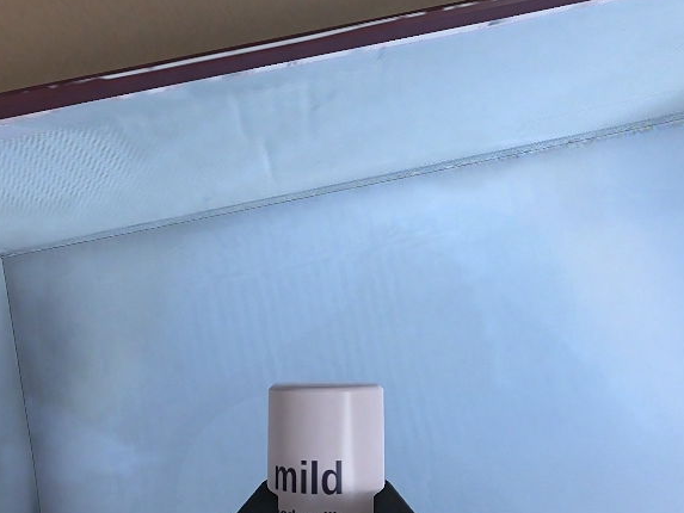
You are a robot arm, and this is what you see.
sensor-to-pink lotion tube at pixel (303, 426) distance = 0.104m
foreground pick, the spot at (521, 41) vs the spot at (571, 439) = the spot at (521, 41)
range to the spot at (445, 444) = 0.212m
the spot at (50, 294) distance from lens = 0.218m
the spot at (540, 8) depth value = 0.136m
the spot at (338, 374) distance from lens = 0.215m
